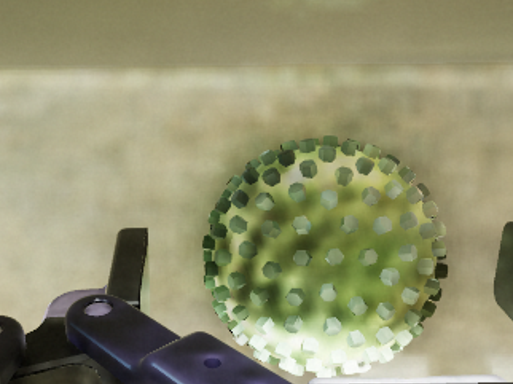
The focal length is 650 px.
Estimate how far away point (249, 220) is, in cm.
16.1
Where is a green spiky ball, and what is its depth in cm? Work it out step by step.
Position in the image: (343, 300)
Opposite edges: (205, 261), (445, 251)
Size in the image = sqrt((445 - 205)^2 + (261 - 251)^2) = 240 px
Actual size ≈ 6.1 cm
Distance from the camera = focal length * actual size / size in the image = 650 * 6.1 / 240 = 16.5 cm
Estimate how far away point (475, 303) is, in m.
0.194
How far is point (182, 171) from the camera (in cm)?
19.1
